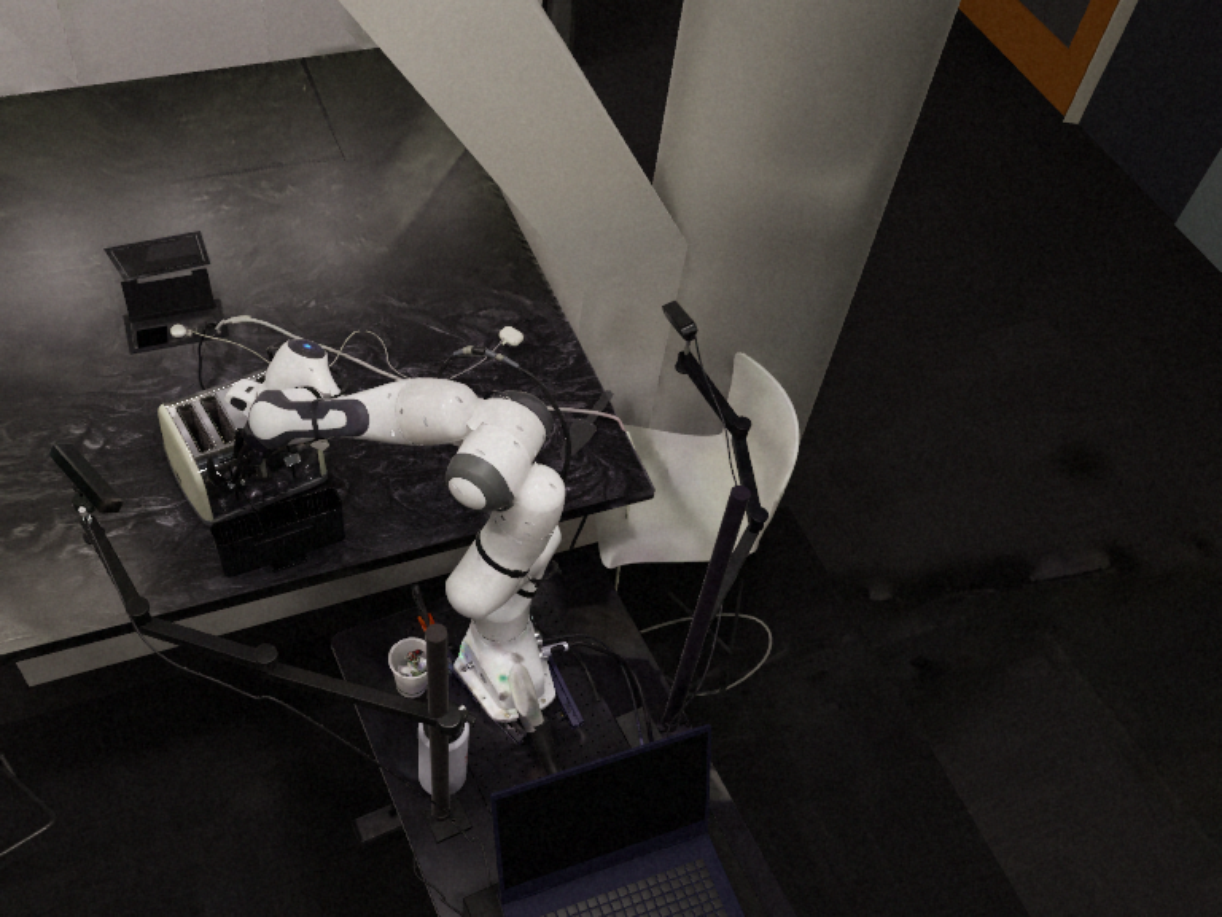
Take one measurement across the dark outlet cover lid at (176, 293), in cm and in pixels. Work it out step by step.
Real span ≈ 19.5 cm
Edge pixels: (126, 302), (211, 288)
Apparent span = √((211 - 126)² + (302 - 288)²) = 86 px
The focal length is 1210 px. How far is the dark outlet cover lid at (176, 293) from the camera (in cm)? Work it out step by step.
Distance from the camera = focal length × real span / apparent span = 1210 × 19.5 / 86 = 274.4 cm
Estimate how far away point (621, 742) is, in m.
2.418
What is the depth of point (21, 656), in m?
2.327
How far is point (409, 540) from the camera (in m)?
2.564
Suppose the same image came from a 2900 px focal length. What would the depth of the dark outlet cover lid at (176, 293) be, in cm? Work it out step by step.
Distance from the camera = focal length × real span / apparent span = 2900 × 19.5 / 86 = 657.6 cm
